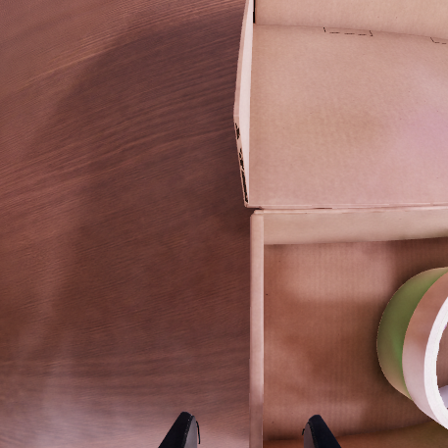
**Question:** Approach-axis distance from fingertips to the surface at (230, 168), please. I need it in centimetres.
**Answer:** 15.6cm in the pointing direction.

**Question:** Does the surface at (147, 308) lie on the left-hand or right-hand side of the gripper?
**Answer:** Looks like left.

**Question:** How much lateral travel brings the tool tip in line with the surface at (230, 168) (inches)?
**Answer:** Roughly 0.5in left.

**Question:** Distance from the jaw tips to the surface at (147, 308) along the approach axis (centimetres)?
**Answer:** About 10.4cm along the axis.

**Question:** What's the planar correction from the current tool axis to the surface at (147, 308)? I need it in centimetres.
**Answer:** It's 6.4cm left and 3.7cm down.

